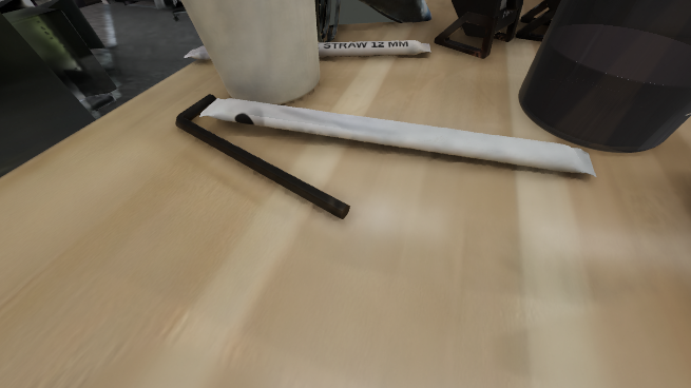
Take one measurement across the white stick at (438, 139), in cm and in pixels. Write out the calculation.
Real size ≈ 23.8 cm
Opposite edges: (209, 106), (590, 162)
Apparent size = √((590 − 209)² + (162 − 106)²) = 385 px
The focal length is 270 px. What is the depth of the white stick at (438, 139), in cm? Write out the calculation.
Depth = focal length × real size / apparent size = 270 × 23.8 / 385 = 16.7 cm
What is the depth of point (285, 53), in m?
0.192
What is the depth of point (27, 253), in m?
0.135
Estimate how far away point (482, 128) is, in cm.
19.2
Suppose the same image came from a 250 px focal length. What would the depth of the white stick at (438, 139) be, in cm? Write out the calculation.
Depth = focal length × real size / apparent size = 250 × 23.8 / 385 = 15.5 cm
